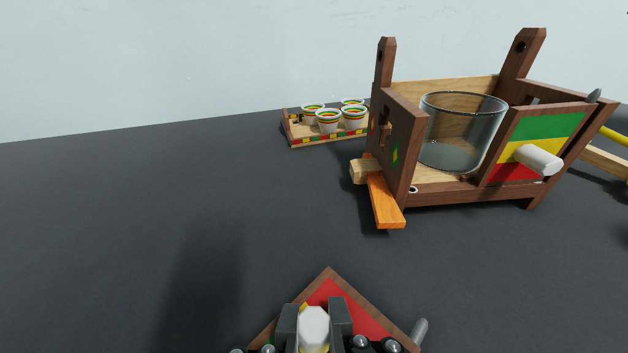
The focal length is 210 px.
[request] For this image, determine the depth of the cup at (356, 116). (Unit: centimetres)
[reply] 31.6 cm.
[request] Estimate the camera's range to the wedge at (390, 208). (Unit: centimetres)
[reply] 16.8 cm from the camera.
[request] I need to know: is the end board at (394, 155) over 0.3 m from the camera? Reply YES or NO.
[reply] NO
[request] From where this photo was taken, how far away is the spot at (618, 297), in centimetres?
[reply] It's roughly 13.4 cm from the lens.
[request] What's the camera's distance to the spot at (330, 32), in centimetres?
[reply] Somewhere near 41.6 cm.
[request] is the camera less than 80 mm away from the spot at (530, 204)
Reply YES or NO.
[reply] NO
